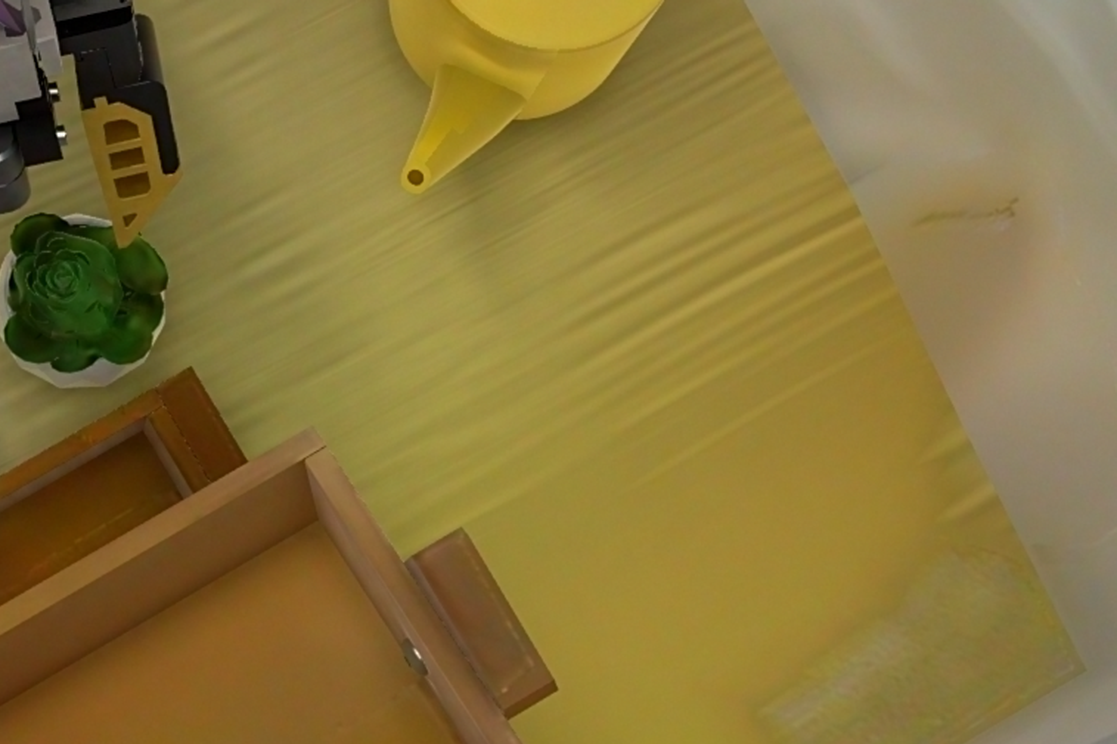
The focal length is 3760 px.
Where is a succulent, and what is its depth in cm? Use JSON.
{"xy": [55, 284], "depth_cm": 128.3}
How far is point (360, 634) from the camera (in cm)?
101.4
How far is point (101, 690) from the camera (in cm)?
101.4
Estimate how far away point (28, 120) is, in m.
1.067
